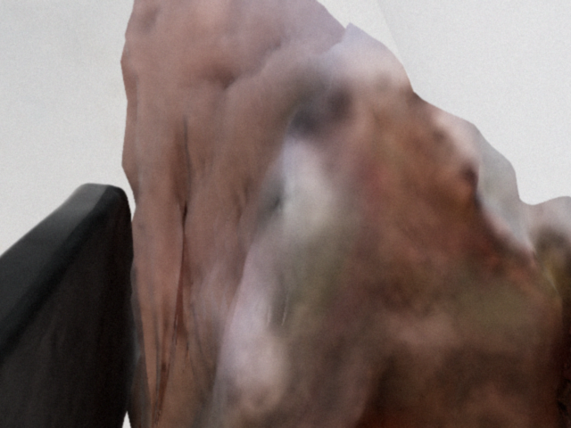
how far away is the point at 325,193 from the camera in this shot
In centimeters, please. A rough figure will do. 7 centimeters
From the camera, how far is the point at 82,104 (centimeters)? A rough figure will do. 26 centimeters
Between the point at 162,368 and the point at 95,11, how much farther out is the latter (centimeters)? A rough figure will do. 19 centimeters
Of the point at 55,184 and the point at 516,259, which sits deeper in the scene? the point at 55,184
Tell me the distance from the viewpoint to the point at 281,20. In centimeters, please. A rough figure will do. 9 centimeters
